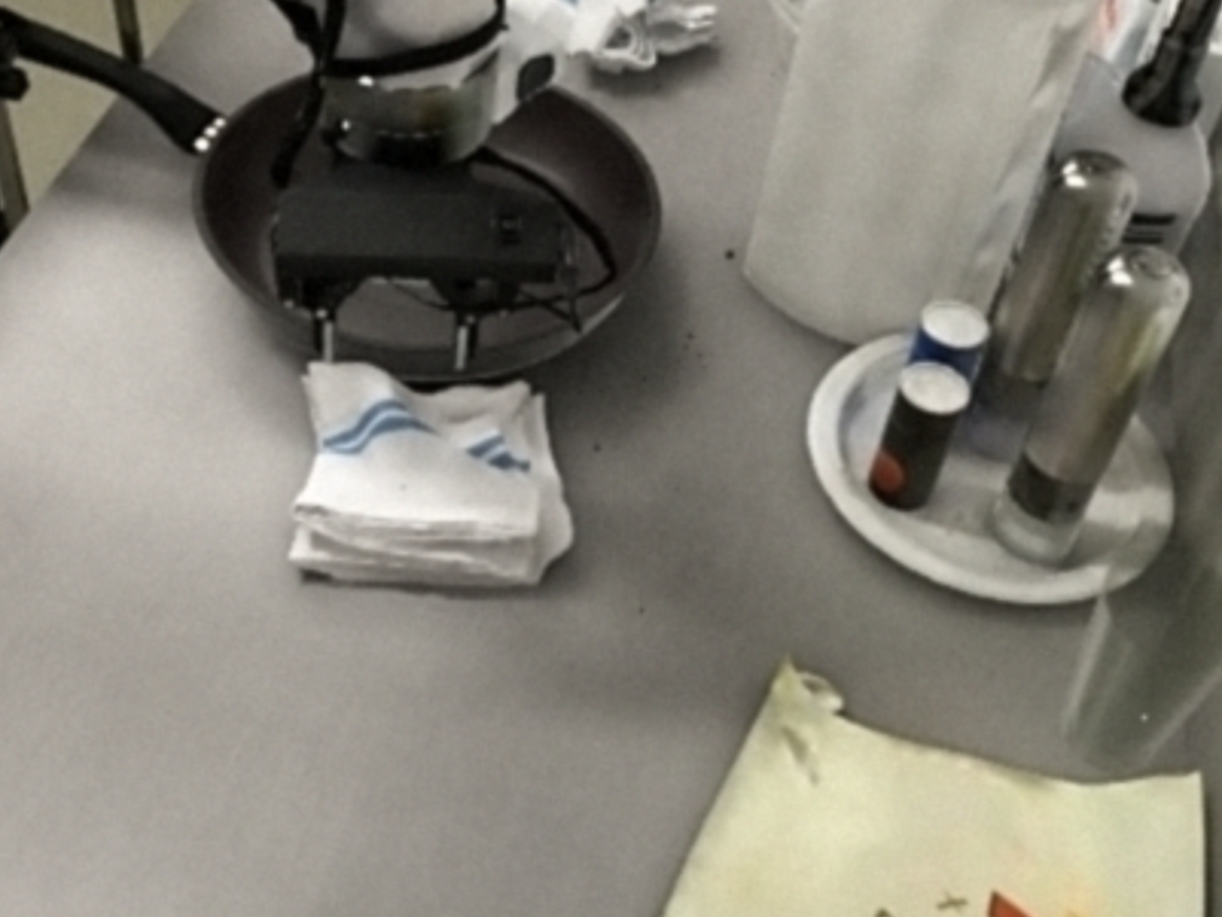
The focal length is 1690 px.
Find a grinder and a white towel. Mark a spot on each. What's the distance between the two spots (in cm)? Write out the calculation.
Grinder: pixel (1074, 455), depth ≈ 95.1 cm
White towel: pixel (489, 501), depth ≈ 95.8 cm
Offset in the image plane ≈ 33.1 cm
Depth offset = 95.8 - 95.1 = 0.7 cm
Distance = √(offset in the image plane² + depth offset²) = √(33.1² + 0.7²) = 33.1 cm
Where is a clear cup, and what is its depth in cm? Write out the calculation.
Pixel: (1159, 601)
Opposite edges: (1063, 737), (1213, 570)
Span in the image = √((1213 - 1063)² + (737 - 570)²) = 224 px
Physical span ≈ 12.5 cm
Depth = focal length · physical span / span in the image = 1690 · 12.5 / 224 = 94.3 cm
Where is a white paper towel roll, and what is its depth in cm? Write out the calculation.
Pixel: (876, 120)
Opposite edges: (789, 68), (1050, 139)
Span in the image = √((1050 - 789)² + (139 - 68)²) = 270 px
Physical span ≈ 16.7 cm
Depth = focal length · physical span / span in the image = 1690 · 16.7 / 270 = 104.5 cm
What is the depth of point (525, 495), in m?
0.960
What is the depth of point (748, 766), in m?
0.894
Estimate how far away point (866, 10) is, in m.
0.987
